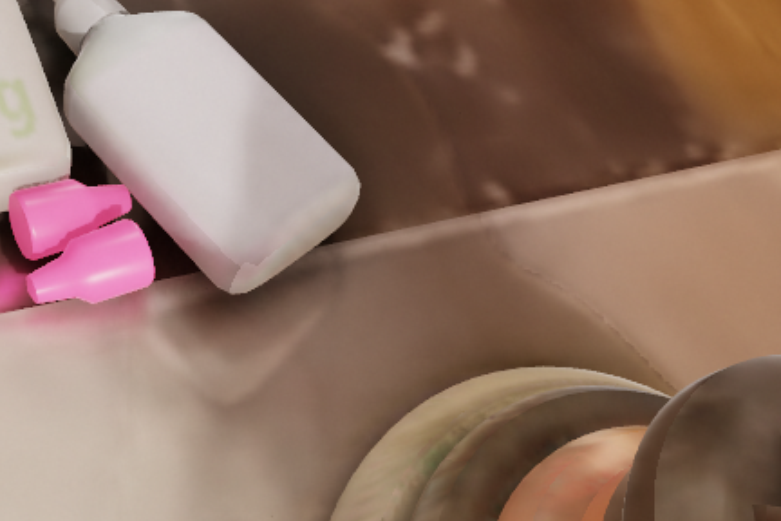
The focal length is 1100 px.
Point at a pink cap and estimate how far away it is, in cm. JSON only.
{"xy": [127, 266], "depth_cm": 22.2}
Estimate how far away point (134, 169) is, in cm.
23.3
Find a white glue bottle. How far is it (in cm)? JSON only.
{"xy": [176, 154], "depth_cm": 23.2}
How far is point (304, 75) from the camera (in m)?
0.277
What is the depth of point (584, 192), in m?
0.275
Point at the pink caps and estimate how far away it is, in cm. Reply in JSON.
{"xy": [75, 216], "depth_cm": 22.6}
